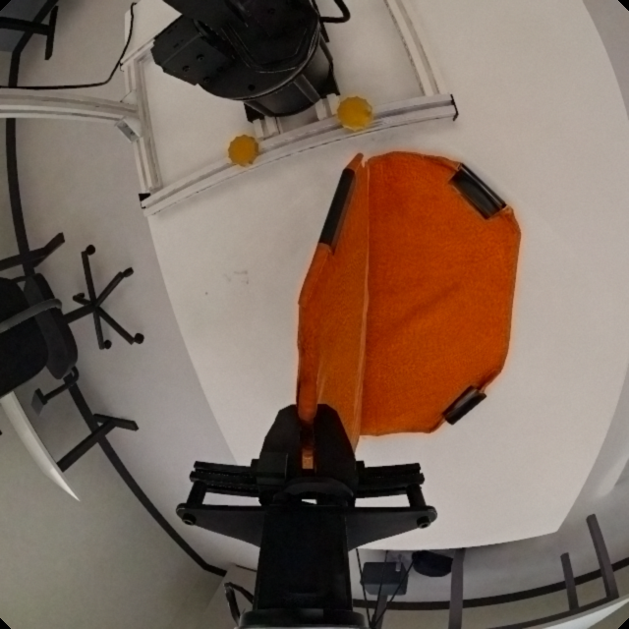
The depth of the orange cloth seen at <376, 275> exceeds that of pixel <343, 389> by 0.058 m.
For pixel <154, 253> versus pixel <126, 48>, the deeper object is pixel <154, 253>.
The scene depth at pixel <302, 58> is 0.124 m.
The distance between the lens and pixel <575, 399> is 0.251 m.
In camera coordinates, pixel <362, 520> has a depth of 0.091 m.
The orange cloth seen at <376, 275> and pixel <362, 520> sit about 0.210 m from each other.
